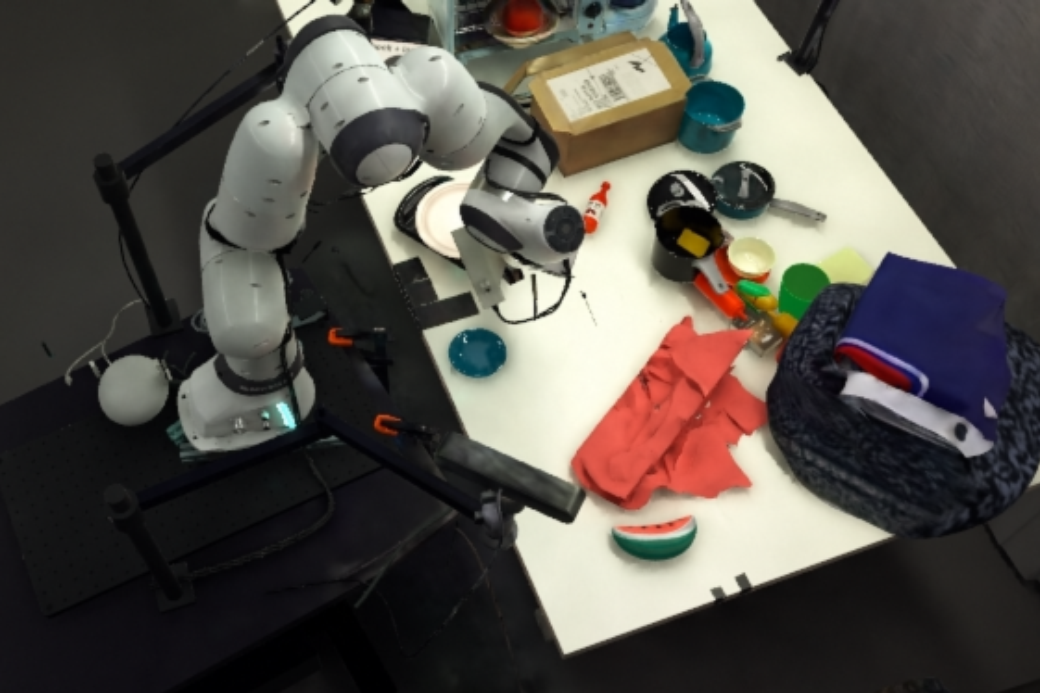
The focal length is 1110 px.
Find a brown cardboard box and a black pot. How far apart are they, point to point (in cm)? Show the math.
Brown cardboard box: pixel (608, 78), depth ≈ 202.2 cm
Black pot: pixel (675, 267), depth ≈ 189.2 cm
Gap in the image plane ≈ 37.1 cm
Depth gap = 202.2 - 189.2 = 13.0 cm
Distance = sqrt(gap in the image plane^2 + depth gap^2) = sqrt(37.1^2 + 13.0^2) = 39.3 cm
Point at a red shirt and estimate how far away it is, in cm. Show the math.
Position in the image: (646, 453)
Edges: (632, 380), (734, 458)
Apparent size = sqrt((734 - 632)^2 + (458 - 380)^2) = 128 px
Real size ≈ 20.2 cm
Distance from the camera = focal length * real size / apparent size = 1110 * 20.2 / 128 = 175.2 cm
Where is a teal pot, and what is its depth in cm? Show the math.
Position in the image: (709, 108)
Edges: (704, 153), (718, 81)
Apparent size = sqrt((718 - 704)^2 + (153 - 81)^2) = 73 px
Real size ≈ 13.7 cm
Distance from the camera = focal length * real size / apparent size = 1110 * 13.7 / 73 = 208.3 cm
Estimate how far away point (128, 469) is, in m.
1.804
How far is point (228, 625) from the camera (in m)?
1.680
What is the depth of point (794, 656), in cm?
237.3
